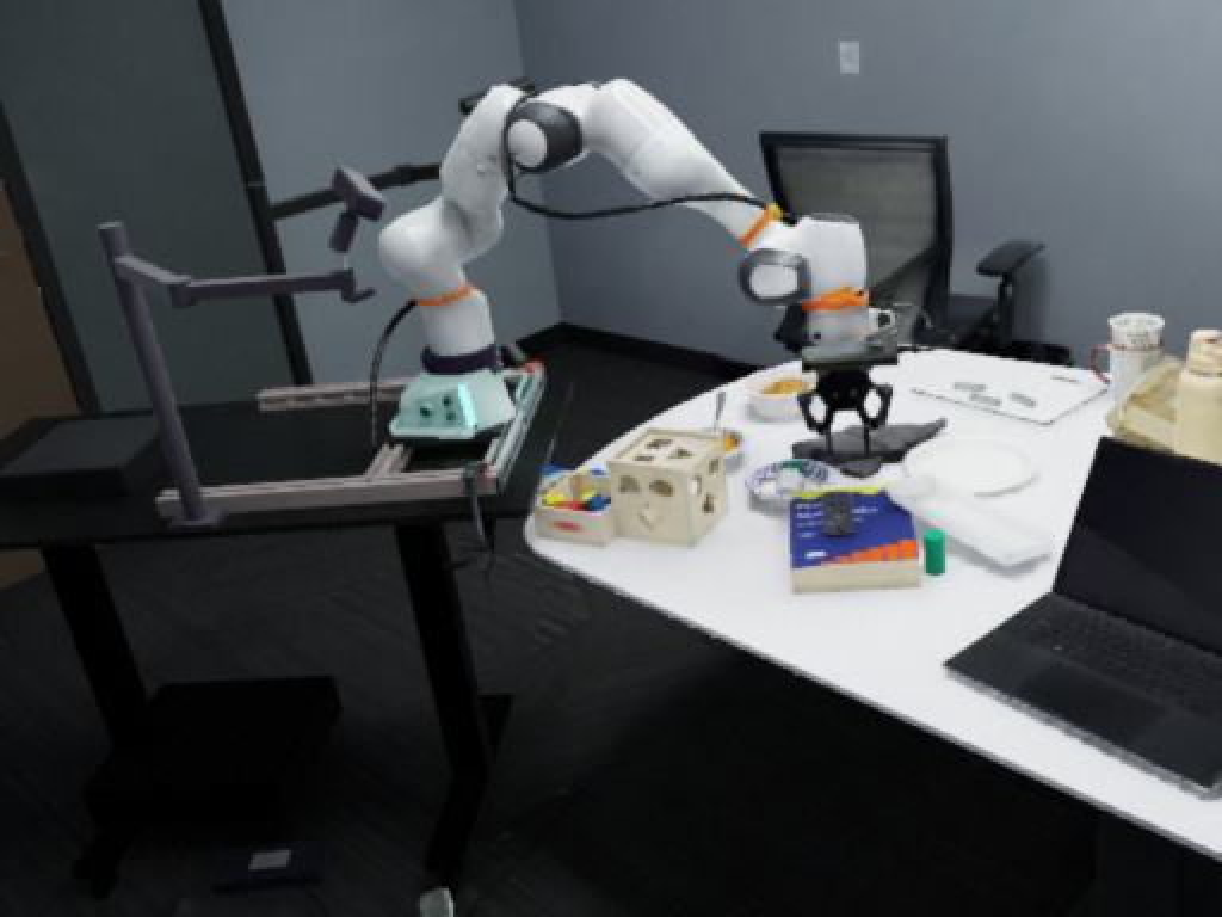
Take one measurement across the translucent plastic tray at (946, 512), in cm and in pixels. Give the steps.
Physical size ~ 25.0 cm
Edge pixels: (890, 482), (1040, 554)
Size in pixels = sqrt((1040 - 890)**2 + (554 - 482)**2) = 166 px
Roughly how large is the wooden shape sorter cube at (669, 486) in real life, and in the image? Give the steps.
Physical size ~ 18.8 cm
Edge pixels: (611, 492), (725, 482)
Size in pixels = sqrt((725 - 611)**2 + (492 - 482)**2) = 114 px
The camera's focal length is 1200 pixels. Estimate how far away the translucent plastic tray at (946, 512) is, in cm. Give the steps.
Distance from the camera = focal length * physical size / size in pixels = 1200 * 25.0 / 166 = 180.7 cm
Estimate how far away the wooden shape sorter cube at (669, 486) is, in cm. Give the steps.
Distance from the camera = focal length * physical size / size in pixels = 1200 * 18.8 / 114 = 197.9 cm
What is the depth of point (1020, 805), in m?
2.369
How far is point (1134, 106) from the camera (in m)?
3.166
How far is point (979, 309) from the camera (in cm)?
352.4
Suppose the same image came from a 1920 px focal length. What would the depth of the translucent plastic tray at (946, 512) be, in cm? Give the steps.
Distance from the camera = focal length * physical size / size in pixels = 1920 * 25.0 / 166 = 289.2 cm
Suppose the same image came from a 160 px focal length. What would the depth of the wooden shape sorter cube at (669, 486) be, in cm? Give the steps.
Distance from the camera = focal length * physical size / size in pixels = 160 * 18.8 / 114 = 26.4 cm
